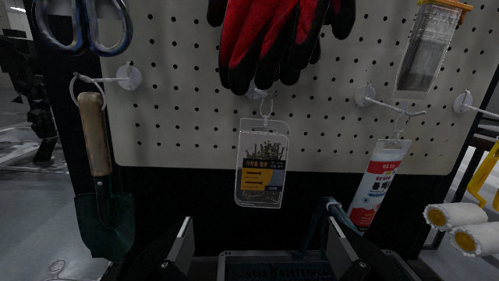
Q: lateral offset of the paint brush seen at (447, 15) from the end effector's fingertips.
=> It comes to 0.195 m right.
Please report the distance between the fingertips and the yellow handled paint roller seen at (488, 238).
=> Distance is 0.357 m.
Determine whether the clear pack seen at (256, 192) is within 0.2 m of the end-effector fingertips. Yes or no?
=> yes
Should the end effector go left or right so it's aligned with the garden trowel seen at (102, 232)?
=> Looks like left.
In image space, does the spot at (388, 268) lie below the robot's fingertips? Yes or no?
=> Yes.
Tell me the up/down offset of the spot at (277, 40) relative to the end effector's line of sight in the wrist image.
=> I'd say 0.140 m up.
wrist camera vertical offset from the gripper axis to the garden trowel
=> It's 0.076 m down.
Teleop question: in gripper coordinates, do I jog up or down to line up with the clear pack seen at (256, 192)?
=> To aim directly at the clear pack seen at (256, 192), the end effector must shift, in its own frame, down.
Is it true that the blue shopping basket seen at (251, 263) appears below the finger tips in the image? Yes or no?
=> Yes.
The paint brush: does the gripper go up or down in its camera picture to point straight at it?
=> It has to go up to point at the paint brush.
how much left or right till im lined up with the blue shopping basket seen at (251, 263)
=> Something like 0.004 m left.
